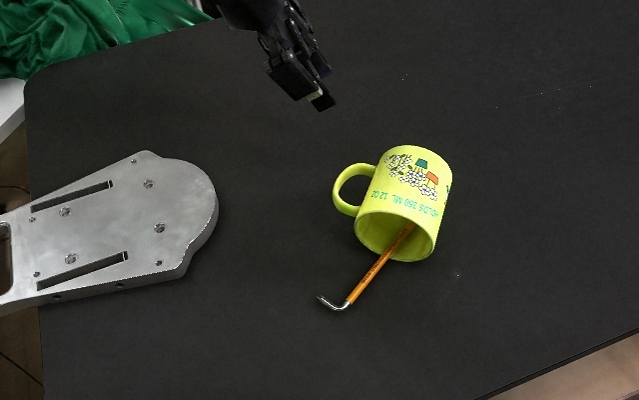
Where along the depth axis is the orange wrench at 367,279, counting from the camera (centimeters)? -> Looks like 57.6 cm.
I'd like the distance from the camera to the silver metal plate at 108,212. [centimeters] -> Depth: 63.7 cm.
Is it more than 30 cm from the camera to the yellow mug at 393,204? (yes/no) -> Yes
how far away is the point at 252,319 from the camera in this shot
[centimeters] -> About 56.6 cm from the camera.
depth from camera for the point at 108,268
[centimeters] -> 59.0 cm, roughly.
